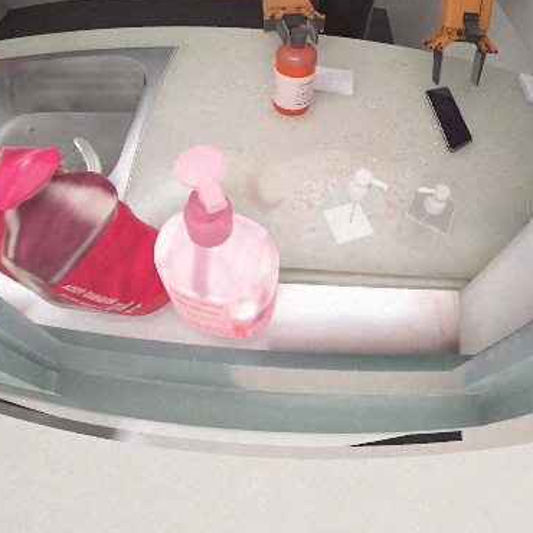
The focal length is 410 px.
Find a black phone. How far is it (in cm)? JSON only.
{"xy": [450, 115], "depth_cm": 74.8}
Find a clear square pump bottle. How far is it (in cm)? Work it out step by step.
Location: (340, 221)
Edge pixels: (344, 177), (363, 237)
Span in pixels = √((363 - 344)² + (237 - 177)²) = 63 px
Physical span ≈ 9.1 cm
Distance from the camera = focal length · physical span / span in pixels = 410 · 9.1 / 63 = 59.2 cm
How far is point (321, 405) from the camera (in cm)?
37.3
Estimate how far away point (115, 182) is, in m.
0.582
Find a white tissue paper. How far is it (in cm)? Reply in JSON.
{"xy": [330, 77], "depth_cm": 76.5}
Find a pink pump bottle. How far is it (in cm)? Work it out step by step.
Location: (244, 291)
Edge pixels: (160, 273), (277, 277)
Span in pixels = √((277 - 160)² + (277 - 273)²) = 117 px
Physical span ≈ 10.1 cm
Distance from the camera = focal length · physical span / span in pixels = 410 · 10.1 / 117 = 35.4 cm
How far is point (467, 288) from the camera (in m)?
0.494
